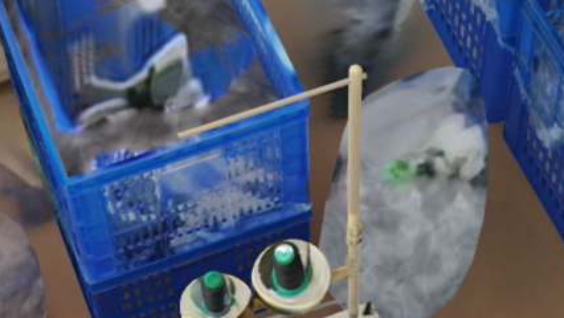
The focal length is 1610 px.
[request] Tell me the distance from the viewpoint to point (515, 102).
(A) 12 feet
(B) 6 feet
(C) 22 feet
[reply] A
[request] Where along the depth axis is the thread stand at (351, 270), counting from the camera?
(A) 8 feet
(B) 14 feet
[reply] A
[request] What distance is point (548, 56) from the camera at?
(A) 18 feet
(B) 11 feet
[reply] B
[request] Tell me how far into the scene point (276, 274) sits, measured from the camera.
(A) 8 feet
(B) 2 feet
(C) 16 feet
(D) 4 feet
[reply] A
